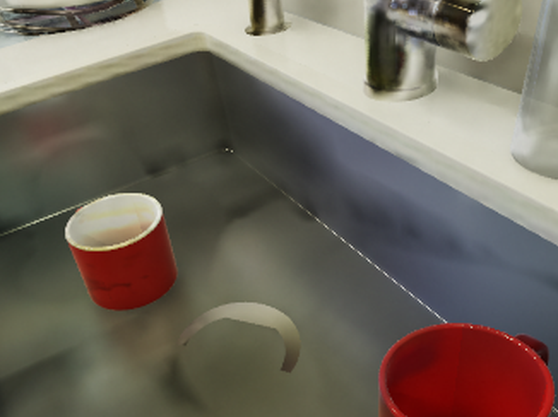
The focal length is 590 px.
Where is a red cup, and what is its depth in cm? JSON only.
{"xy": [100, 240], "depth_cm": 56.1}
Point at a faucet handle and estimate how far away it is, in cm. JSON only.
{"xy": [471, 12], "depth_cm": 33.8}
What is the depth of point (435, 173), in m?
0.39
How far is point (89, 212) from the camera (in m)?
0.54
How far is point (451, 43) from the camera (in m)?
0.36
